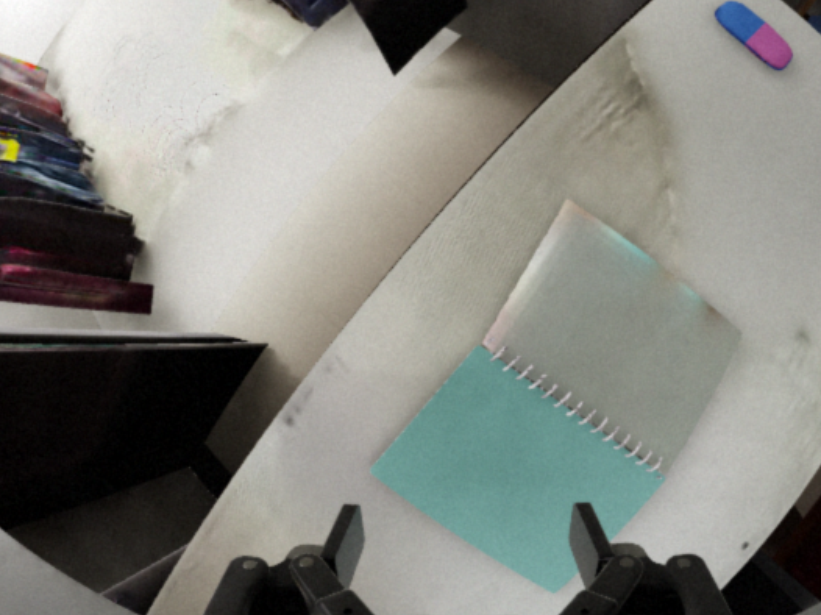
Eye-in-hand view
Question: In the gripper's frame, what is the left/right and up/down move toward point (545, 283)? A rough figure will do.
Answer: Move 6 centimetres right and 9 centimetres up.

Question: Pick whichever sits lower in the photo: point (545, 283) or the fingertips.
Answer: The fingertips are lower in the photo.

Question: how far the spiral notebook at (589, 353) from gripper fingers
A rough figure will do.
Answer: That's about 15 centimetres.

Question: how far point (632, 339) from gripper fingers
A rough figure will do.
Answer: That's about 18 centimetres.

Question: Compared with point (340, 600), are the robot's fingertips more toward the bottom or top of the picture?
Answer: The robot's fingertips are nearer the top of the picture than point (340, 600).

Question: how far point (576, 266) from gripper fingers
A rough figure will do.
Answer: That's about 19 centimetres.

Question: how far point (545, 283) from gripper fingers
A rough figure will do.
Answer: That's about 17 centimetres.

